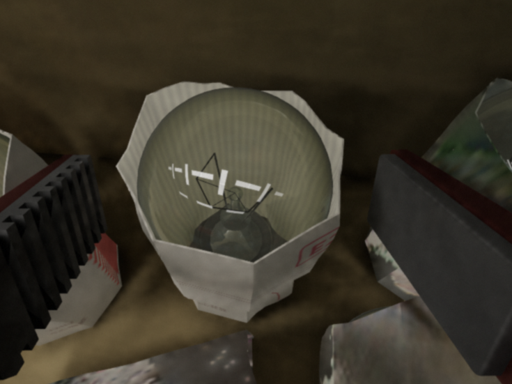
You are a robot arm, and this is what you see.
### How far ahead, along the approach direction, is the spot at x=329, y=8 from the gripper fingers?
The spot at x=329, y=8: 0.033 m.

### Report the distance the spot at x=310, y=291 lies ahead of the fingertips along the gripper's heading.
0.030 m in the pointing direction.

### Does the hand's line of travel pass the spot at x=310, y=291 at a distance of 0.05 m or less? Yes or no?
No.

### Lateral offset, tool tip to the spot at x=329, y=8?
Roughly 0.027 m to the right for the spot at x=329, y=8.

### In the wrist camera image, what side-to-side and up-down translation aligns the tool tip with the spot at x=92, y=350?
I'd say 0.054 m to the left and 0.075 m down.

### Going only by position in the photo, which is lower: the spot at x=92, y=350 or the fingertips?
In the photo, the spot at x=92, y=350 appears lower than the fingertips.

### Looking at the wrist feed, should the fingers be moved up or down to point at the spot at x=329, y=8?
Move up in the image.

